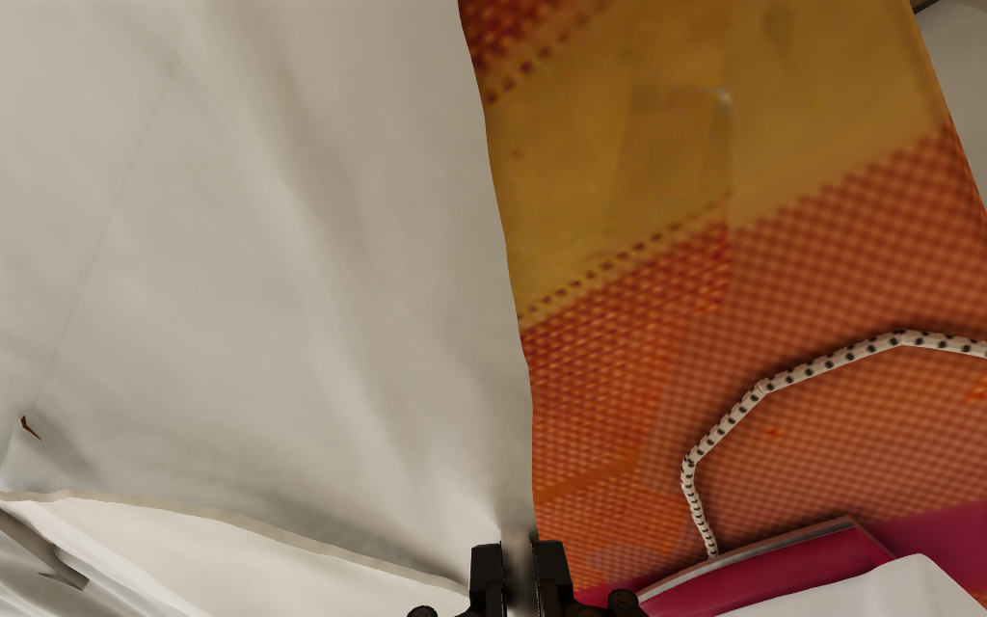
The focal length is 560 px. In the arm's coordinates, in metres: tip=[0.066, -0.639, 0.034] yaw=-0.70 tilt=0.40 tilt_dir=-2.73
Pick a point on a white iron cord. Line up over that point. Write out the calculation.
White iron cord: pixel (712, 548)
Where the gripper would land: (537, 364)
Offset right in the image ≈ 0.088 m
Offset up in the image ≈ -0.113 m
Image right, in the arm's axes = (cos(yaw), sin(yaw)) = (cos(-0.70), sin(-0.70)) = (0.765, -0.644)
Image up, in the arm's axes = (-sin(yaw), cos(yaw)) = (0.644, 0.765)
Move = offset right · image right + offset up · image up = 0.088 · (0.765, -0.644) + (-0.113) · (0.644, 0.765) = (-0.005, -0.143) m
Goal = tip + move = (0.066, -0.639) + (-0.005, -0.143) = (0.061, -0.782) m
Length of the move = √((-0.005)² + (-0.143)²) = 0.143 m
Lined up to begin with (within 0.02 m)? 0.143 ≥ 0.02, so no
